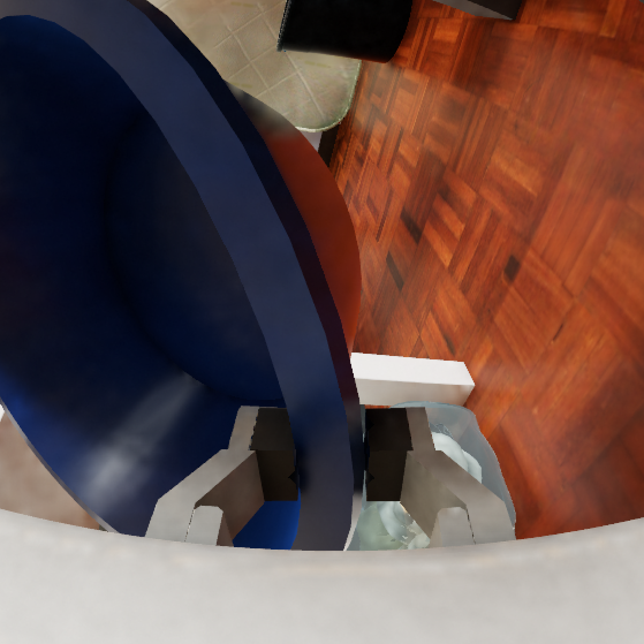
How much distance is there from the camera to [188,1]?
3.622 feet

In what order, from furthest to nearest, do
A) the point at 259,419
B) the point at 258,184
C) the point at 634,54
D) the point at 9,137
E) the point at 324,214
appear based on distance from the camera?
the point at 634,54 > the point at 9,137 > the point at 324,214 > the point at 259,419 > the point at 258,184

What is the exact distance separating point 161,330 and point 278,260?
0.725ft

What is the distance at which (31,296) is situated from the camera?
0.24 metres

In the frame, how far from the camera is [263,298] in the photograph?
8.1 centimetres

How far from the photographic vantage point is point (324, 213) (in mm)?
137

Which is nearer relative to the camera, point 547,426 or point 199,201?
point 199,201

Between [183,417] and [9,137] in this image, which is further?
[183,417]

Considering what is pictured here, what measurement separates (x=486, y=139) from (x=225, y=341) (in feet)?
1.62

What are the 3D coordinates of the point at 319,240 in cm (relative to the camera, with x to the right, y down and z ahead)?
(-0.1, -2.3, 12.3)

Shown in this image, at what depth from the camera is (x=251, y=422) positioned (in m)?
0.10

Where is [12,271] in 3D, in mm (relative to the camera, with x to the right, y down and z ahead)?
(-188, -31, 226)

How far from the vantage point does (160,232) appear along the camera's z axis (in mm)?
236

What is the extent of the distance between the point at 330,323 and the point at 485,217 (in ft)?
1.76

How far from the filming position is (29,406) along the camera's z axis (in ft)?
0.77

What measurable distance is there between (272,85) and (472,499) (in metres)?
1.47

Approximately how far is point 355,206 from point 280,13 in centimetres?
68.4

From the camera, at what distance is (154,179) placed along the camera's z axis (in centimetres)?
22.2

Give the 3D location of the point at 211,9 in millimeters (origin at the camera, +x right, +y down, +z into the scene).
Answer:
(-352, -969, 1130)

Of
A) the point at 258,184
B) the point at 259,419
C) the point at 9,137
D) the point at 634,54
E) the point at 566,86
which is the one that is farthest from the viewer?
the point at 566,86

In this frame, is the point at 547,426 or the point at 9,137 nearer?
the point at 9,137

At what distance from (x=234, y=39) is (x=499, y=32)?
98.1 centimetres

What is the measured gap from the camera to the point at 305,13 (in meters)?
0.85
